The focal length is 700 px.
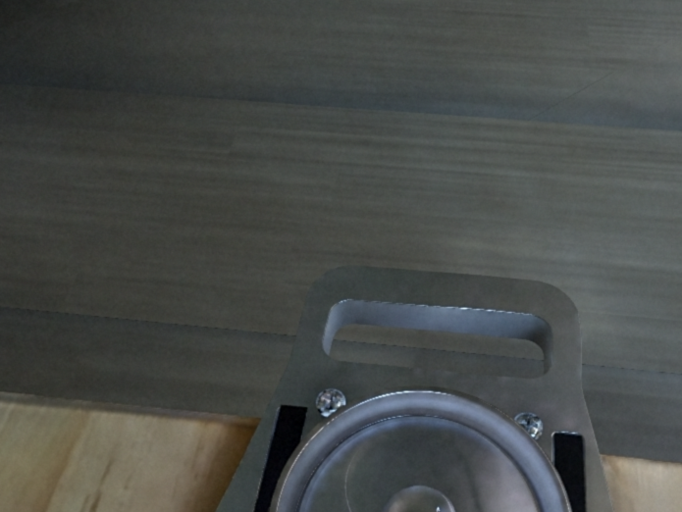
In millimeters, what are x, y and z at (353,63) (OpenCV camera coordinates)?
(33, -459, 1682)

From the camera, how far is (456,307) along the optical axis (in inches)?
12.23

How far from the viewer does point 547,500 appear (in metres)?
0.117

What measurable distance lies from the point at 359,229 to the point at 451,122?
36.2 cm

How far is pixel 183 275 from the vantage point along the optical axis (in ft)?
4.313

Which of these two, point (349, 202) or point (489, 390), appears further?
point (349, 202)

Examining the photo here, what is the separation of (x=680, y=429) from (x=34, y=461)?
99.8 cm

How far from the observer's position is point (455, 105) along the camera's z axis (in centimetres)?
155.7

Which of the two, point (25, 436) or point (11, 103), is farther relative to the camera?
point (11, 103)

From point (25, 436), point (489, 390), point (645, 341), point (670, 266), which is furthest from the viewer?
point (670, 266)

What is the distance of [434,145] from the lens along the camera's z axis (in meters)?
1.479

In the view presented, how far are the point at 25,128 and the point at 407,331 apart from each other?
1.001 m

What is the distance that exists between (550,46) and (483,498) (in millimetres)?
1715

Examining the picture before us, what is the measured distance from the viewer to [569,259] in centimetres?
125.8

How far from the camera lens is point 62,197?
1.469 m

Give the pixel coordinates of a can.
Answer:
[409, 469]

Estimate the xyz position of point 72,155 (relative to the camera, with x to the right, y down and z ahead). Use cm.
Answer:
(-56.8, -21.2, 154.8)

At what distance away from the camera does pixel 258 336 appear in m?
1.215
